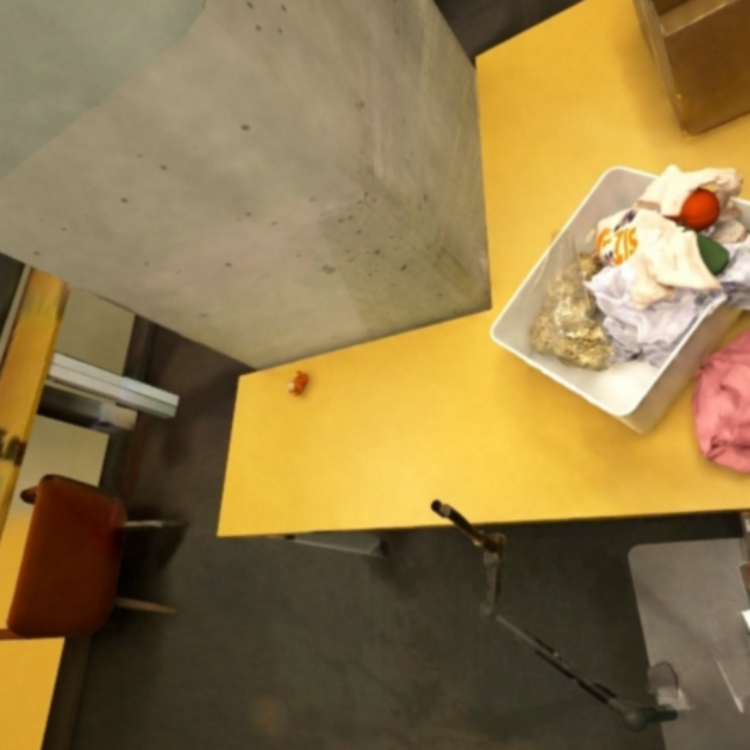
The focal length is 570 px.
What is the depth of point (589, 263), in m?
1.026
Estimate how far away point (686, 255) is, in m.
0.846
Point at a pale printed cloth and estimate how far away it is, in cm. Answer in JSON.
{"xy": [642, 227], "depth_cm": 93.4}
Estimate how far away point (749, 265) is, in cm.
83.5
